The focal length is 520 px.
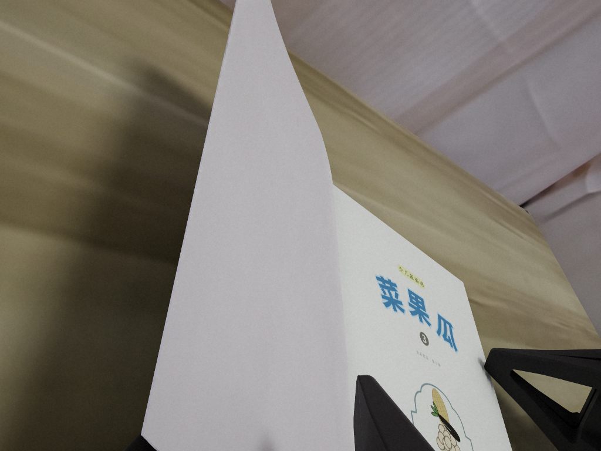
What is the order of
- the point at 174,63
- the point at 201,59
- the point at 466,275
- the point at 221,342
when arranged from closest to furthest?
the point at 221,342, the point at 174,63, the point at 201,59, the point at 466,275

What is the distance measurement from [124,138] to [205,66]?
0.309ft

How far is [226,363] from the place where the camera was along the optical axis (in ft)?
0.333

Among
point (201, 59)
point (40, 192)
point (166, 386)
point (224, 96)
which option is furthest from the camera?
point (201, 59)

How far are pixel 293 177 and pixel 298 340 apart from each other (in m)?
0.069

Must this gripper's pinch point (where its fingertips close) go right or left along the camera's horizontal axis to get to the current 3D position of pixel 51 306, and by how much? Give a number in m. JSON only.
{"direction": "left", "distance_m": 0.067}

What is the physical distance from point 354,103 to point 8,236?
0.327 m

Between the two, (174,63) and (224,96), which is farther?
(174,63)

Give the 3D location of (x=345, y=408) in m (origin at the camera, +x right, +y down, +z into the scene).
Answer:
(0.016, 0.066, 0.186)

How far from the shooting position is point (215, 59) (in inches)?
11.61

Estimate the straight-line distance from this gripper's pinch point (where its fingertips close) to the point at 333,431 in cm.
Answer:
6.3

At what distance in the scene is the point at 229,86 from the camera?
135 mm

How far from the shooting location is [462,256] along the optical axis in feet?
1.387

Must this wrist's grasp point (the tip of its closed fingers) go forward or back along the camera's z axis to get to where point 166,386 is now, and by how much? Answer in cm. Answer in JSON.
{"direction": "back", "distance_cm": 3.2}

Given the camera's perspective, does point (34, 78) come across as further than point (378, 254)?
No

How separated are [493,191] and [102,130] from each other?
53.1 cm

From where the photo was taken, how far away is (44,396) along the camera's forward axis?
133 mm

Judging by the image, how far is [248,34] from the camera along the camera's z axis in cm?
17.0

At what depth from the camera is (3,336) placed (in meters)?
0.133

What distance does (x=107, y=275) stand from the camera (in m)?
0.166

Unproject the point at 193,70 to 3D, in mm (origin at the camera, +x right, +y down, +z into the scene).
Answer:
(-56, -81, 271)

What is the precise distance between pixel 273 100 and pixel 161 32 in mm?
110

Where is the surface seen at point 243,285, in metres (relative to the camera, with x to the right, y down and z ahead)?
(-0.013, 0.014, 0.121)

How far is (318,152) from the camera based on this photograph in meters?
0.260

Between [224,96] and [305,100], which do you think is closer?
[224,96]

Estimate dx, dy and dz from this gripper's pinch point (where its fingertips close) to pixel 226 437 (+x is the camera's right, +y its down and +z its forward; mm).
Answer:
(-10, 3, -12)

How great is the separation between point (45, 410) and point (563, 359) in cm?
27.4
